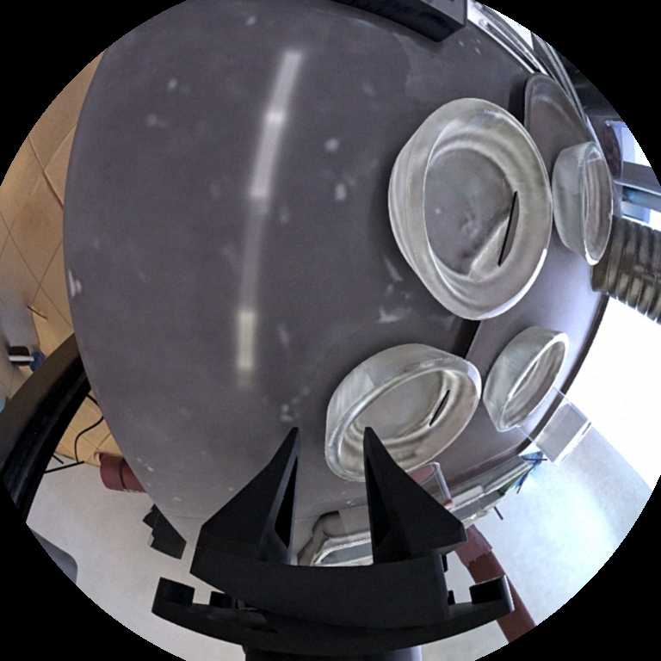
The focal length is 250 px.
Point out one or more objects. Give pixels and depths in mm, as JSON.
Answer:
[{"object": "round glass dish", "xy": [386, 405], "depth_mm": 151}]

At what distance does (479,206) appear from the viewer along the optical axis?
105 millimetres

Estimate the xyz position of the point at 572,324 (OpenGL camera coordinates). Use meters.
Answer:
(0.300, 0.007, -0.203)

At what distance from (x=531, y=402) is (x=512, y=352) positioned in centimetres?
9.0

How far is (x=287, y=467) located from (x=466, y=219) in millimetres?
145

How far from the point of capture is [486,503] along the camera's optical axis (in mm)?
311

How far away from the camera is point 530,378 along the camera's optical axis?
19.2 centimetres

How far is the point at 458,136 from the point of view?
0.260 feet

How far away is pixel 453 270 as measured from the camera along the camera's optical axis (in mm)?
114

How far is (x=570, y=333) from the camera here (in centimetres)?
20.9

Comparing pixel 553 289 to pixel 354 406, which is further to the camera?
pixel 553 289

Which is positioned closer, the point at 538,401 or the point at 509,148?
the point at 509,148

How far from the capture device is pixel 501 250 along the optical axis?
0.370 ft

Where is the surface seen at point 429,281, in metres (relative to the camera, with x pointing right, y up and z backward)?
(0.037, 0.018, -0.088)

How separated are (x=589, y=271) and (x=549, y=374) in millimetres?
143

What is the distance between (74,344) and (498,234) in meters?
0.776

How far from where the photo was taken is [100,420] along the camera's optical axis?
94.6 centimetres

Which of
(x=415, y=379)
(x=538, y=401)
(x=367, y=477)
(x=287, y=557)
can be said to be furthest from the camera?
(x=538, y=401)
